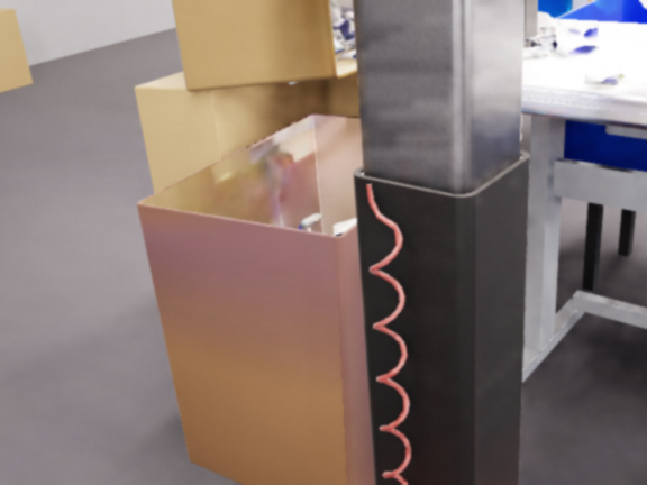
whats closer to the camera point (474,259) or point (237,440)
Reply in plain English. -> The nearer to the camera, of point (474,259) and point (237,440), is point (474,259).
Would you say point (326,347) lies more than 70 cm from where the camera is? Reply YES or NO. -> YES
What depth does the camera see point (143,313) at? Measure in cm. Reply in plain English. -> Point (143,313) is at a depth of 223 cm.
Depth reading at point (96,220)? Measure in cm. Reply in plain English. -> Relative to the camera, point (96,220) sits at a depth of 286 cm.
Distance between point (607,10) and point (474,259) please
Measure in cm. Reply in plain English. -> distance from point (607,10) to point (474,259) is roughly 148 cm
